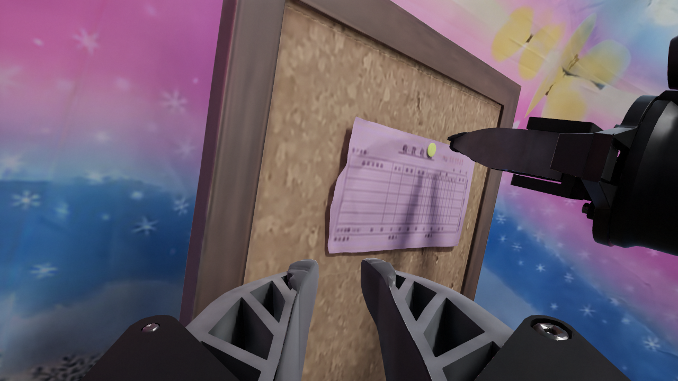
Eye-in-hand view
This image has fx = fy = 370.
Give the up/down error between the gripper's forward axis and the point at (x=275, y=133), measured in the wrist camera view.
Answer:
44 mm up.
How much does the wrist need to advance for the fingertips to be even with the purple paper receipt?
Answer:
141 mm.
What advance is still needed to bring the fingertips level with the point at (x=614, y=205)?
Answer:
51 mm.
